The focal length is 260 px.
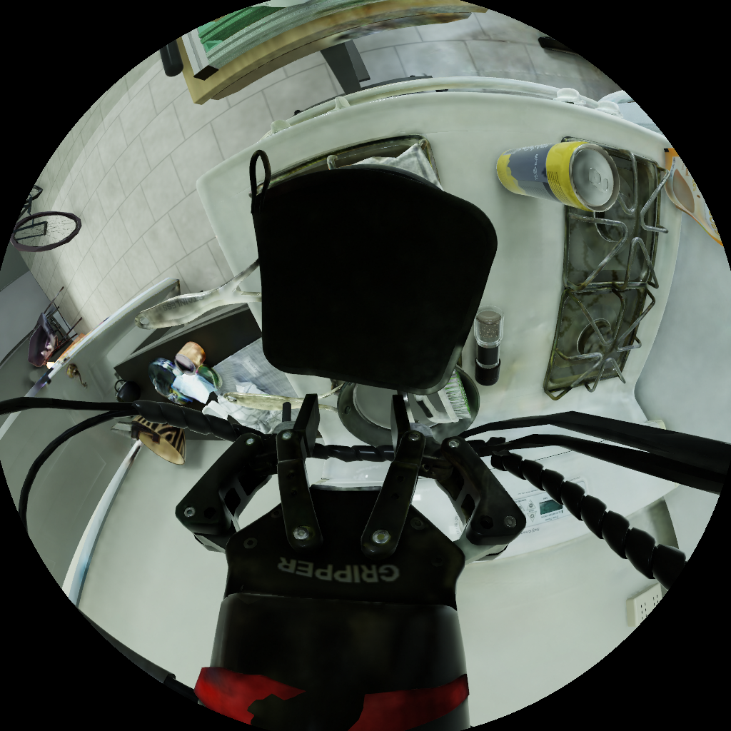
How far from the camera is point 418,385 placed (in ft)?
0.761

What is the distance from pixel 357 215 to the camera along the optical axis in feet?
0.516

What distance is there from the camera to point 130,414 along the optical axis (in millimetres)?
101

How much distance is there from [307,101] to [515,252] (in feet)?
3.807

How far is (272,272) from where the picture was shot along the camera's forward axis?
0.182 metres

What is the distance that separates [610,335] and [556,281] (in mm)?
186

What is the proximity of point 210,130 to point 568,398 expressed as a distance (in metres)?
1.724

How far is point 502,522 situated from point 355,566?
0.055 meters

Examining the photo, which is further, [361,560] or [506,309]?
[506,309]

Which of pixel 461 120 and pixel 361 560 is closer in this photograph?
pixel 361 560

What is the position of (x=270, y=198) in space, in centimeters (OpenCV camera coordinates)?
(-6.2, -10.8, 13.7)

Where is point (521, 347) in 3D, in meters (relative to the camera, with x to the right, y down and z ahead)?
(0.251, -0.029, 0.367)

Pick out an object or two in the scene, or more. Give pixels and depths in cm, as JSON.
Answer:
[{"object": "grate", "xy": [561, 308], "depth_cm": 30.9}, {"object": "spice mill", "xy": [491, 318], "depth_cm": 30.1}, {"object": "can", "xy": [577, 167], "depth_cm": 9.8}, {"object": "dark grey frying pan", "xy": [347, 388], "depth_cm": 36.5}]

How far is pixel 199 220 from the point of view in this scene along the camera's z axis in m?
1.052

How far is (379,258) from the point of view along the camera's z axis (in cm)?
18.2

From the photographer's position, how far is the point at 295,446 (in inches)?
4.46

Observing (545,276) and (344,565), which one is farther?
(545,276)

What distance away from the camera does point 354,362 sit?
0.780 ft
